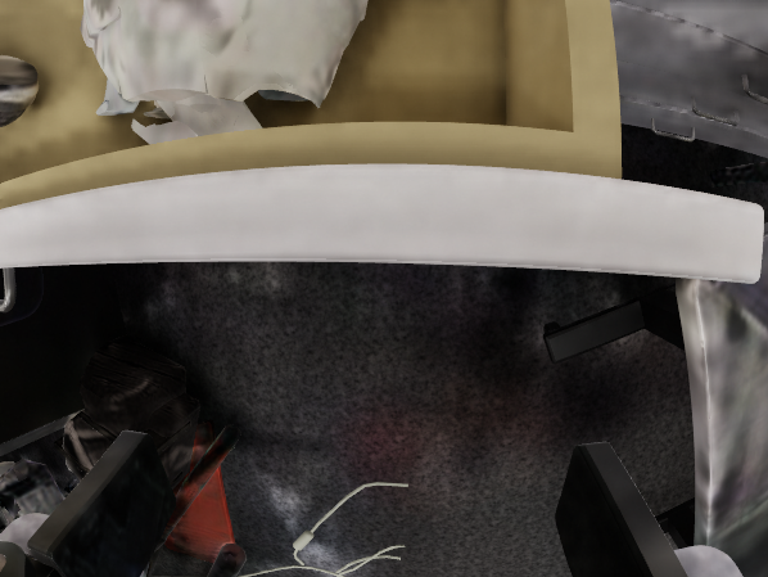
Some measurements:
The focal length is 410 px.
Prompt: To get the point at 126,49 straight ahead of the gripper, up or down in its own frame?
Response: up

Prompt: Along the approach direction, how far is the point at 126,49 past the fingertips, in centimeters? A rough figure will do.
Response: roughly 7 cm

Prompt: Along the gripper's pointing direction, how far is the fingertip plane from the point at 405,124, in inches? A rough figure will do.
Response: roughly 1 in

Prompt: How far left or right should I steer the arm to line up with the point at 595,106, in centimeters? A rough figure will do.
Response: right 6 cm

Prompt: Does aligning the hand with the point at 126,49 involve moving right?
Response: nope

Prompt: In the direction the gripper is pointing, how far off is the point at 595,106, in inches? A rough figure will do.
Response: roughly 1 in

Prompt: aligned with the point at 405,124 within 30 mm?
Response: nope

